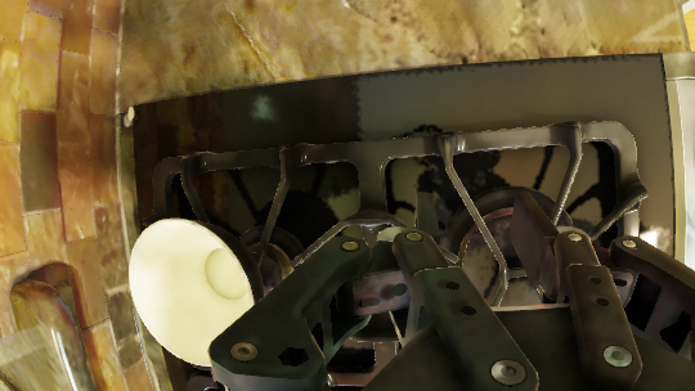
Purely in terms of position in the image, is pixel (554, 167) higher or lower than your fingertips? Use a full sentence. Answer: In the image, pixel (554, 167) appears higher than the fingertips.
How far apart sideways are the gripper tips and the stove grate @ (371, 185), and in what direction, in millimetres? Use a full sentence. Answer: Lining my fingers up with the stove grate @ (371, 185) takes a sideways move of 54 millimetres to the left.
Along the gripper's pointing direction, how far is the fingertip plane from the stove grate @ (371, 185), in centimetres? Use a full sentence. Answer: In the pointing direction, the distance still to close between the jaws and the stove grate @ (371, 185) is 16.1 centimetres.
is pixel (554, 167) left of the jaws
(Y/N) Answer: N
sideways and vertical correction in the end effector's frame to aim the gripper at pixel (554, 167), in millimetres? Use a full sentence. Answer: To line the gripper up with pixel (554, 167) in its own frame, it should move 105 millimetres to the right and 46 millimetres down.
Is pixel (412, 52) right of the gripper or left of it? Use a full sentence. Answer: Measured against the claw, pixel (412, 52) lies left.
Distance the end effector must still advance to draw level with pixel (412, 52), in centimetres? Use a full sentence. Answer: Moving straight along its axis, the tool tip reaches the level of pixel (412, 52) after 22.3 centimetres.
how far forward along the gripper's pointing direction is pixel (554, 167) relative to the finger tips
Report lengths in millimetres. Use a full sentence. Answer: The axial distance from the jaws to pixel (554, 167) is 175 millimetres.
